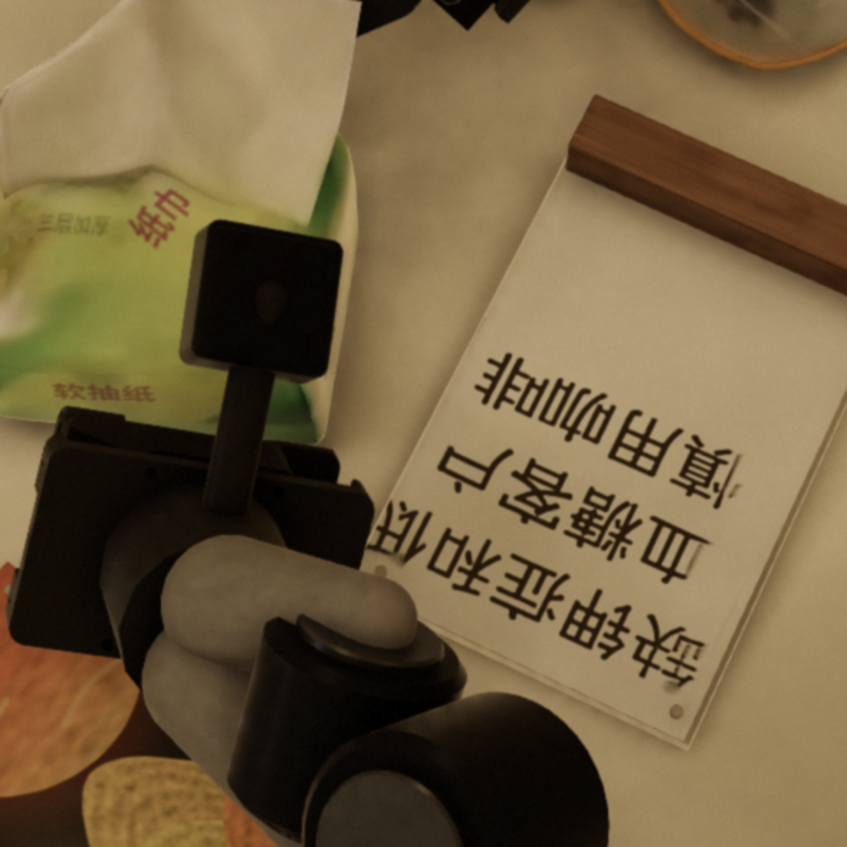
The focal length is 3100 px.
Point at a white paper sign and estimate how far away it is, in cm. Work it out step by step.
Pixel: (663, 436)
Edge pixels: (516, 670), (755, 165)
Span in pixels = √((755 - 516)² + (670 - 165)²) = 559 px
True span ≈ 19.7 cm
Distance = focal length × true span / span in pixels = 3100 × 19.7 / 559 = 109.2 cm
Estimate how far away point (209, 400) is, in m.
1.049
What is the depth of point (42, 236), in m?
1.034
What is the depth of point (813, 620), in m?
1.070
